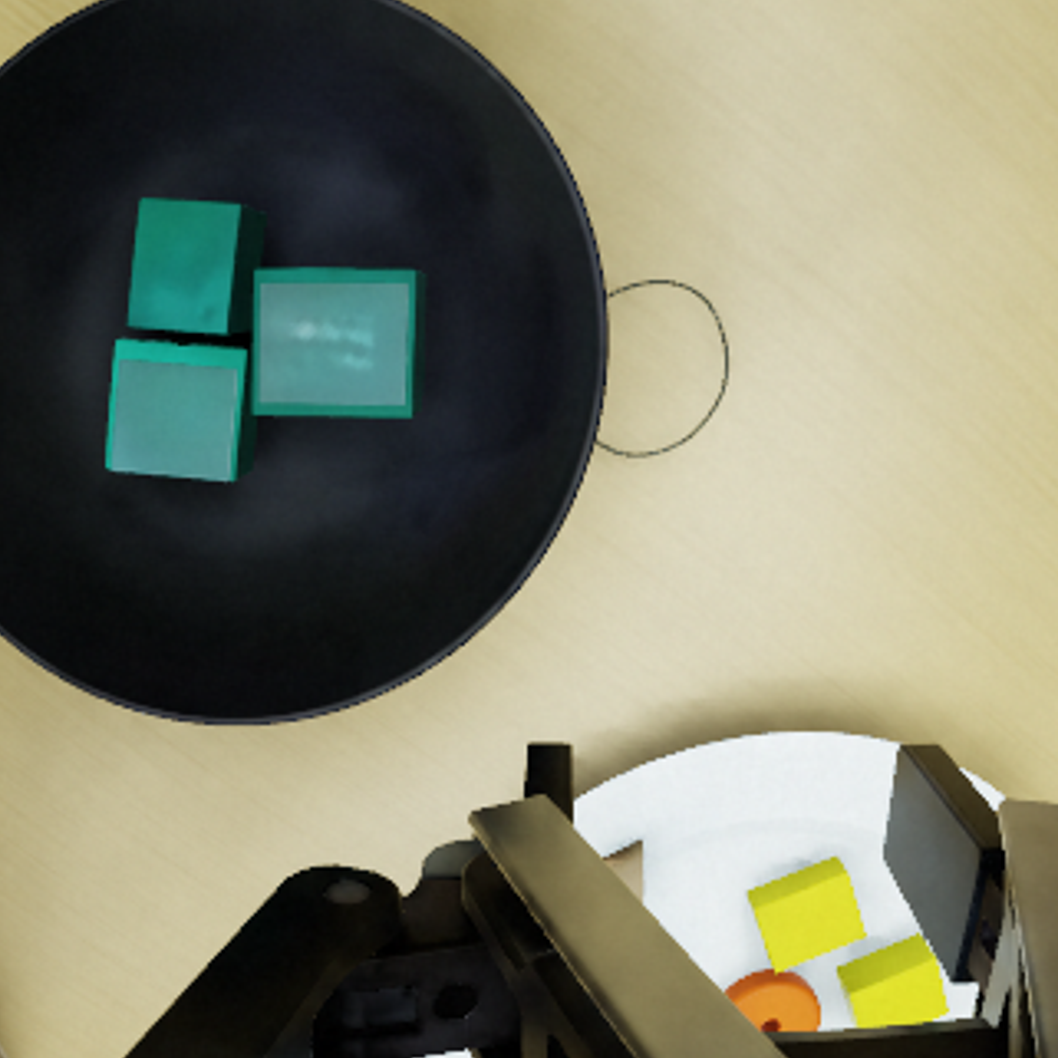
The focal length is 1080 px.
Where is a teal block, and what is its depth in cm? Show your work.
Position in the image: (163, 416)
Endpoints: (178, 477), (189, 343)
Span in the image = sqrt((189 - 178)^2 + (477 - 343)^2) = 134 px
Real span ≈ 3.4 cm
Depth = focal length * real span / span in the image = 1080 * 3.4 / 134 = 27.4 cm
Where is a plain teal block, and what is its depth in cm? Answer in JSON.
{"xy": [192, 265], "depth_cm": 24.0}
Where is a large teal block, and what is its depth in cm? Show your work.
Position in the image: (364, 334)
Endpoints: (253, 342), (424, 342)
Span in the image = 424 - 253 = 171 px
Real span ≈ 4.2 cm
Depth = focal length * real span / span in the image = 1080 * 4.2 / 171 = 26.5 cm
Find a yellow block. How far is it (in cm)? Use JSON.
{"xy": [795, 908], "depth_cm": 31.9}
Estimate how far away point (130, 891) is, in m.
0.322
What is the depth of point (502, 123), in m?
0.225
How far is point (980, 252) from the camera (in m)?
0.290
